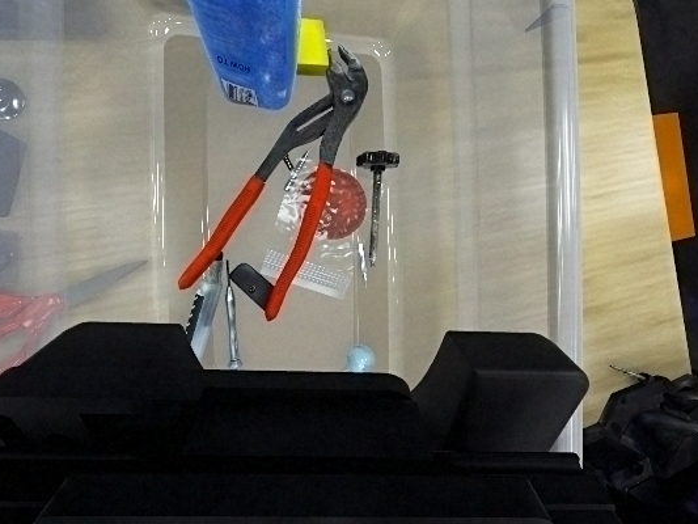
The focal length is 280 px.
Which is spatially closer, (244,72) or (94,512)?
(94,512)

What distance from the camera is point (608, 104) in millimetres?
321

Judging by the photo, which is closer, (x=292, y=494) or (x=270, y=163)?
(x=292, y=494)

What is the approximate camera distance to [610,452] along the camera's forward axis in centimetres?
28.8

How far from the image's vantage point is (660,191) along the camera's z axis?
337mm

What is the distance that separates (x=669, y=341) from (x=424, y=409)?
0.449 m

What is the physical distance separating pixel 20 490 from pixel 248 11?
187 mm

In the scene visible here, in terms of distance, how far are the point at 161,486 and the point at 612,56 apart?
1.617 feet

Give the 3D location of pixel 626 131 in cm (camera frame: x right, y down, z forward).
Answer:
(30.6, -14.5, 32.7)

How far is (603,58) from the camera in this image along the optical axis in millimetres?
320

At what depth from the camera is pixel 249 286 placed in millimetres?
226

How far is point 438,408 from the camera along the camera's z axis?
0.056m

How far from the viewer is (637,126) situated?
1.082 ft

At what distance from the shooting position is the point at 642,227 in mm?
331

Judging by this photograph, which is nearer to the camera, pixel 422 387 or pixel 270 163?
pixel 422 387

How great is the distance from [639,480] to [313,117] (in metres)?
0.446

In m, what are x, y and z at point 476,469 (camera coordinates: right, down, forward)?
(0.017, 0.028, 0.038)
